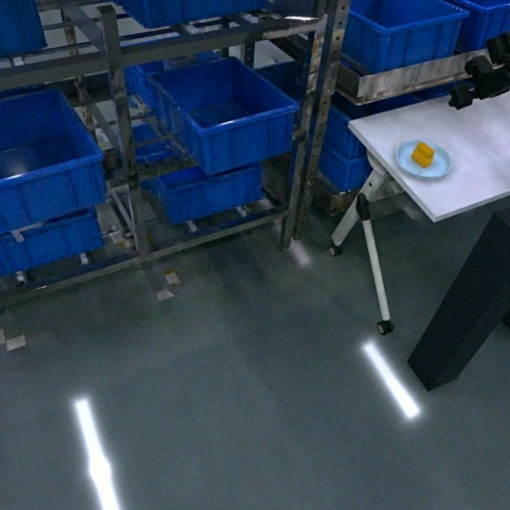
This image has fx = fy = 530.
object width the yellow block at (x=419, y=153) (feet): 0.2
